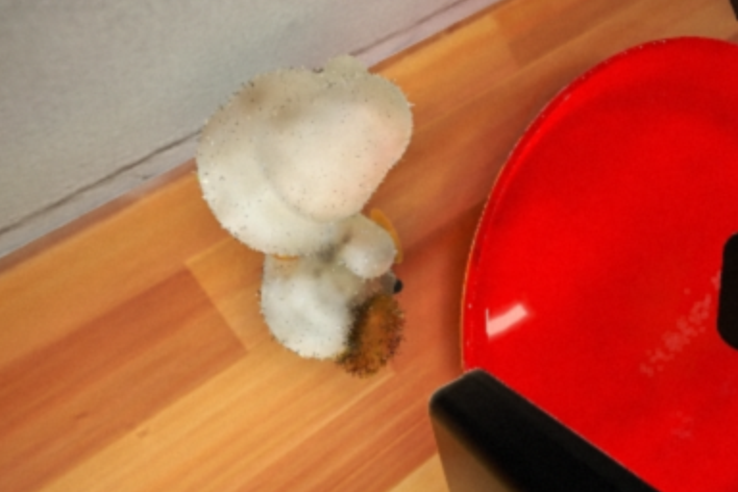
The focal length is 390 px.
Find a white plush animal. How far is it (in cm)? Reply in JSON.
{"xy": [318, 133], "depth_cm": 6.1}
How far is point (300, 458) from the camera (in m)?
0.113
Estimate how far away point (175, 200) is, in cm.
10.3
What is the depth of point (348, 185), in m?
0.066
